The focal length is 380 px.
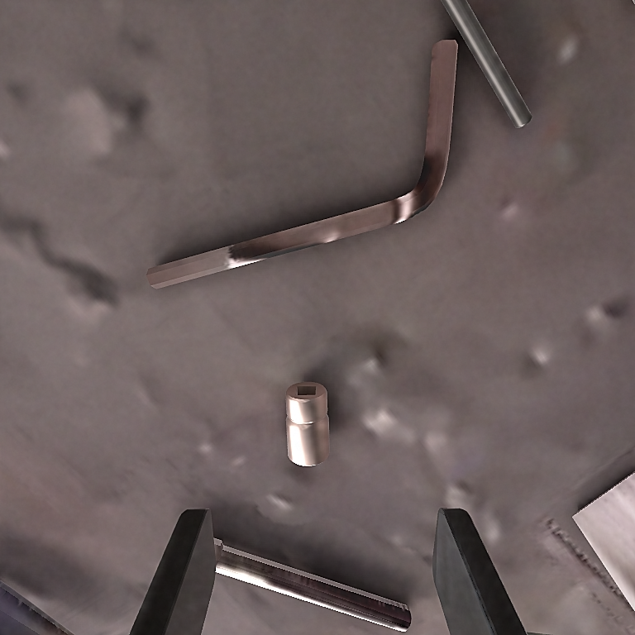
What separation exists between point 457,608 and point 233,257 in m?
0.104

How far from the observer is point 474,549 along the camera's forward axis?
0.075 meters

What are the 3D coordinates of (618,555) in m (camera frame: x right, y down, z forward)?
(0.100, 0.079, 0.126)

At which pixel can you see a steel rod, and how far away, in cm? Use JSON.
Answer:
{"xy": [347, 603], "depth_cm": 15.3}

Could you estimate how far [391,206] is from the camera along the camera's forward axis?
113 mm

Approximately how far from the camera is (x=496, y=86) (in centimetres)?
10.3

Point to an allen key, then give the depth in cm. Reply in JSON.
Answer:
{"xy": [439, 103], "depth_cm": 10.5}

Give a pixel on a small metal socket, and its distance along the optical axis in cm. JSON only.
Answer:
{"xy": [302, 414], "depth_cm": 12.3}

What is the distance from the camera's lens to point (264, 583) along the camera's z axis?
0.489 feet

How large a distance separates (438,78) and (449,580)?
0.124 metres

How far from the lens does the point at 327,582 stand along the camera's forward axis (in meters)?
0.156

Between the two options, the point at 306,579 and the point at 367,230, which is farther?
the point at 306,579

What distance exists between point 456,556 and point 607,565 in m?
0.091

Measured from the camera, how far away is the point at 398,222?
116mm

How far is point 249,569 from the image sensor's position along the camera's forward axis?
149 mm

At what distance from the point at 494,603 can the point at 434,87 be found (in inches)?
4.74

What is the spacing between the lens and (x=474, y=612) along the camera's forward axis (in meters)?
0.068

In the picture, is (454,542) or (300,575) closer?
(454,542)

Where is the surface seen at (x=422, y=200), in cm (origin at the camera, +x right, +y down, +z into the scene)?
(3.1, -3.5, 11.2)

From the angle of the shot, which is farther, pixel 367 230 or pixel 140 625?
pixel 367 230
